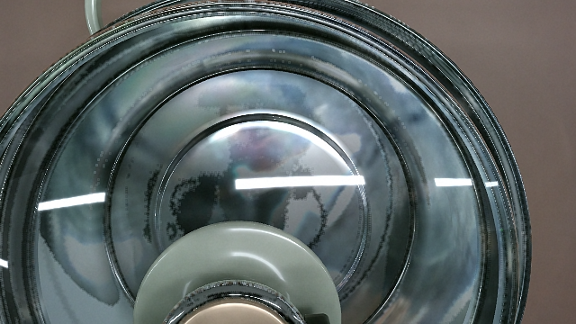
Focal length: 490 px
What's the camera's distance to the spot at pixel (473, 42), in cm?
34.5

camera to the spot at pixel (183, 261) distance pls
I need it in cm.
16.0

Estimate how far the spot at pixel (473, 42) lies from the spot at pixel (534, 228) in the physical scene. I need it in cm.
14.4

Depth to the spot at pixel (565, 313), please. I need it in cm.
37.2

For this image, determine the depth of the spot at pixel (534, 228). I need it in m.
0.363

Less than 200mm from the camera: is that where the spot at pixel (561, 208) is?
no

